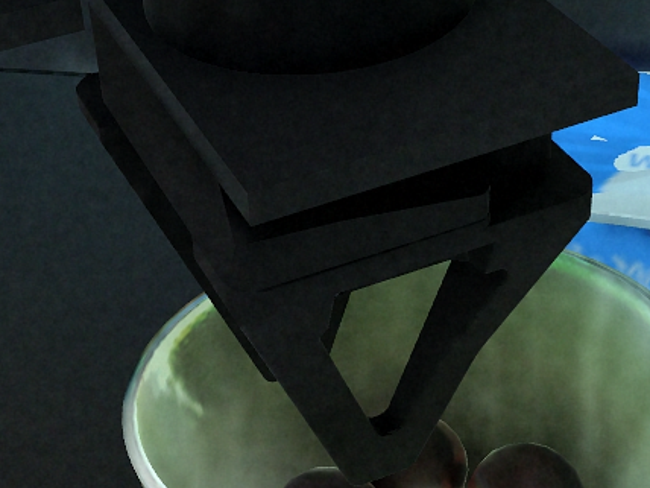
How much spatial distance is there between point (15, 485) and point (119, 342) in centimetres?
12.5

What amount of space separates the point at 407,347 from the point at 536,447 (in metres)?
0.044

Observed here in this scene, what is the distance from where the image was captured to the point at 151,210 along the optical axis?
294 millimetres

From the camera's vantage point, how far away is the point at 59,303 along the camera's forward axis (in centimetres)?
71.3

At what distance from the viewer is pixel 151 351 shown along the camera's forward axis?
0.320 m

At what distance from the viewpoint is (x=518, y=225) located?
0.830 ft

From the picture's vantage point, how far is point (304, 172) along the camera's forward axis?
0.215 metres

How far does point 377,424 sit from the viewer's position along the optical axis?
29.7cm

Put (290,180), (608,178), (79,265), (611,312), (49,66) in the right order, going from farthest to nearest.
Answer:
(79,265) > (49,66) > (608,178) > (611,312) > (290,180)

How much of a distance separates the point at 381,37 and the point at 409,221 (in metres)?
0.030

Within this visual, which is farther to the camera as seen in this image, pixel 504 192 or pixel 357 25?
pixel 504 192

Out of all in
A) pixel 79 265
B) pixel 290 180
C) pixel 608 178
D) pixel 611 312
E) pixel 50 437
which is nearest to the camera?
pixel 290 180

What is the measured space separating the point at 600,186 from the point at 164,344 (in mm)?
164

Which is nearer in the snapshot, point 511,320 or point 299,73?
point 299,73

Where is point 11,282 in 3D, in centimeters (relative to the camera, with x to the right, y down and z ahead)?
(-14.8, 1.8, 71.5)

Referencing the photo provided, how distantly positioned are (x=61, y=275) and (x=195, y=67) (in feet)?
1.564

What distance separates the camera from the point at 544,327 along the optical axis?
0.349 meters

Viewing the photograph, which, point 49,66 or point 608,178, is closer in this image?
point 608,178

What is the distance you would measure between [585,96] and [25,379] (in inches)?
21.91

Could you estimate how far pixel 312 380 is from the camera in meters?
0.267

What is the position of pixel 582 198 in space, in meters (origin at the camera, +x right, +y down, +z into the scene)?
(0.044, -0.008, 0.256)

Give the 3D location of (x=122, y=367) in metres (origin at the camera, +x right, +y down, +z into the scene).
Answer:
(-0.097, 0.059, 0.722)

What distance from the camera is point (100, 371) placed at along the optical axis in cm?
72.8
